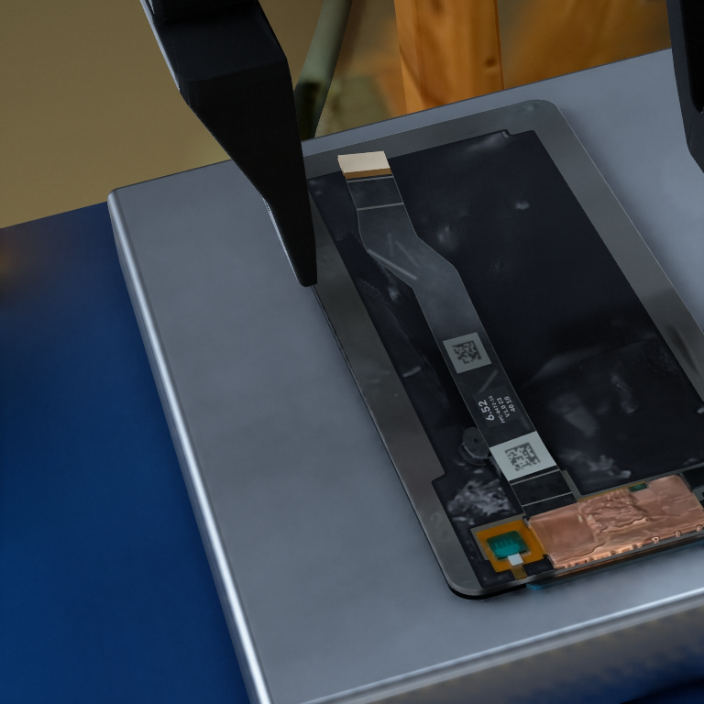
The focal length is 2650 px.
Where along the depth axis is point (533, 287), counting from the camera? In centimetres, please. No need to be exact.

The camera is 59 centimetres from point (533, 287).

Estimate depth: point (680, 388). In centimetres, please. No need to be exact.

I'd say 55 centimetres.

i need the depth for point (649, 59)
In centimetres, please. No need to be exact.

66 centimetres from the camera.

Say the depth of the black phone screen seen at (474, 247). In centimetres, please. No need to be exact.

About 60 centimetres from the camera.

